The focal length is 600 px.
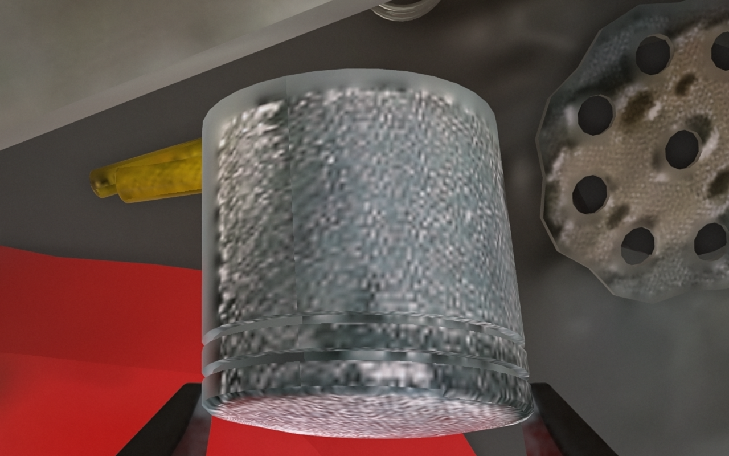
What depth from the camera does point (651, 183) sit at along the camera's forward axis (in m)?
0.251

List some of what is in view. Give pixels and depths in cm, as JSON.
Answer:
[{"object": "silver piston", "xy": [352, 267], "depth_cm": 9.6}]

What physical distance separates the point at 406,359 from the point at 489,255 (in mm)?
26

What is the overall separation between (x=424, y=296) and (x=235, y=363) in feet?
0.111

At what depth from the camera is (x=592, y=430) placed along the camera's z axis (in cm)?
10.5

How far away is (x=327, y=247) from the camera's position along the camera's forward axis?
3.84 inches

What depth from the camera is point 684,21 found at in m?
0.247

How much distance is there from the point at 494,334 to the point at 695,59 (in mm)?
203

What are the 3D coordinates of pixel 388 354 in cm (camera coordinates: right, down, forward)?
(0.4, 2.0, 9.3)

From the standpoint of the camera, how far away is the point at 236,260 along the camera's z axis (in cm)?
10.4

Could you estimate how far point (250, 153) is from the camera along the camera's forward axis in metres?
0.109

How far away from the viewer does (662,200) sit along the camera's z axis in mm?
252

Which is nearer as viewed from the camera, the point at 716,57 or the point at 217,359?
the point at 217,359

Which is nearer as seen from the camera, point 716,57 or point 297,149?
point 297,149

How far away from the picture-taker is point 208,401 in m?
0.105

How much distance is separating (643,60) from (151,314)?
0.220 m

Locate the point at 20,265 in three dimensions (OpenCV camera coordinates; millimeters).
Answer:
(-136, 15, 239)

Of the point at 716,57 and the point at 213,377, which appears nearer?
the point at 213,377
